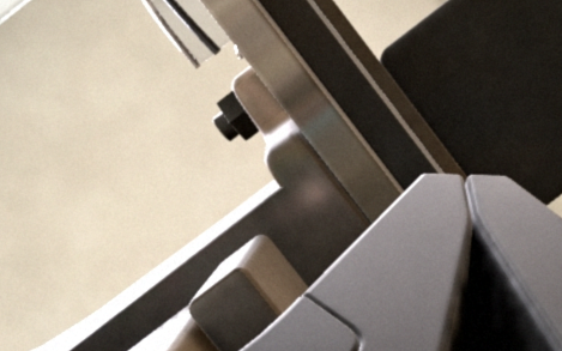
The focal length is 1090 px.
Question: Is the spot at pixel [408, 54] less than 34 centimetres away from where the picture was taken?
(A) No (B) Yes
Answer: A

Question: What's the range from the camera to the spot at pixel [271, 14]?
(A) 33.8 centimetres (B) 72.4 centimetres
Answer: A

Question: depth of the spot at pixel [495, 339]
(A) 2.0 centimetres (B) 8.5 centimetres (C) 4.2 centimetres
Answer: B

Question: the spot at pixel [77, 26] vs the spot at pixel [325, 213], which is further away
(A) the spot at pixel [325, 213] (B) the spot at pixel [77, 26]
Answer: B

